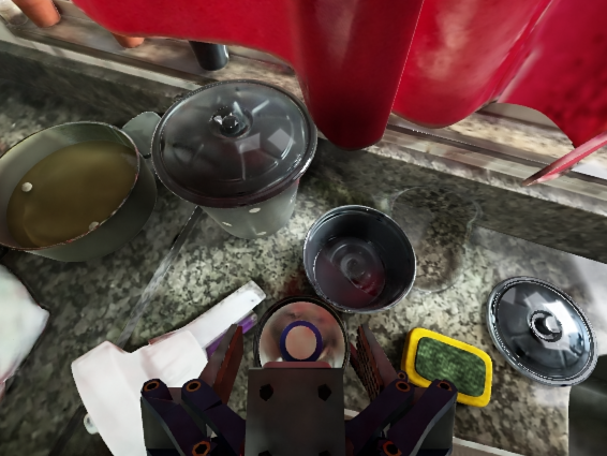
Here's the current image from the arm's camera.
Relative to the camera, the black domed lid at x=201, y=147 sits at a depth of 29.7 cm.
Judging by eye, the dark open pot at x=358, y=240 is 43.6 cm from the camera.
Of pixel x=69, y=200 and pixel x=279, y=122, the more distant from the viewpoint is pixel x=69, y=200.
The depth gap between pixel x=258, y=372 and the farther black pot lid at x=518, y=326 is 29.1 cm.
